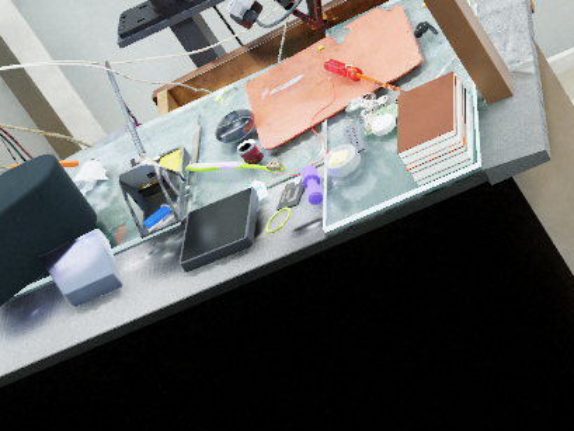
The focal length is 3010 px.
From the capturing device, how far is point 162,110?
4.770 m

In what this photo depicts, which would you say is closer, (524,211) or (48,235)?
(524,211)

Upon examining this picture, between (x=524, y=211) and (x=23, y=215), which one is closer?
(x=524, y=211)

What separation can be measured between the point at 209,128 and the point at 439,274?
52.7cm

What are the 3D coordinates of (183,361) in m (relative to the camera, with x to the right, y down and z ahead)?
(-0.149, 0.209, 4.307)

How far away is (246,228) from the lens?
13.933 ft

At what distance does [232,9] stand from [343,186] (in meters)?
0.351

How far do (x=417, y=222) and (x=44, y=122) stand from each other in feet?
5.888

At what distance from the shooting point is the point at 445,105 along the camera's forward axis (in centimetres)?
410.8

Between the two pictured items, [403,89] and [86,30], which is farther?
[86,30]

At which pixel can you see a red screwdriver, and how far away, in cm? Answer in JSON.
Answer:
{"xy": [354, 73], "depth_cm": 438.4}

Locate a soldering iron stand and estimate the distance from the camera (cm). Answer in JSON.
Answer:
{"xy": [142, 176], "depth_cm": 439.3}

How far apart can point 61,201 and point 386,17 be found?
1.833 ft

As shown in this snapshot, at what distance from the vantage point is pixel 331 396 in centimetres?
433.5

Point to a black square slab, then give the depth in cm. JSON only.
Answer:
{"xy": [205, 244], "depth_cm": 426.8}

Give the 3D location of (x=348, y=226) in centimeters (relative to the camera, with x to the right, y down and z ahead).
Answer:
(8.5, 1.6, 415.3)

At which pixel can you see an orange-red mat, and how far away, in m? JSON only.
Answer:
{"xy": [372, 37], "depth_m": 4.472}

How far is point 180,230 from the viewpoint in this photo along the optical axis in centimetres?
437.2

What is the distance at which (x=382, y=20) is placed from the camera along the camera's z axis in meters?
4.495

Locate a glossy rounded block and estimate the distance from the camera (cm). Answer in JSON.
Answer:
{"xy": [93, 270], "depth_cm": 434.4}

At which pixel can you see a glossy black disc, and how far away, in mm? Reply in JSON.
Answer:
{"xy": [229, 127], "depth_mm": 4443}

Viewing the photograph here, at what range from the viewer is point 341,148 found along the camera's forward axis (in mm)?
4244

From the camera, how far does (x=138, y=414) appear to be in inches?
172.01
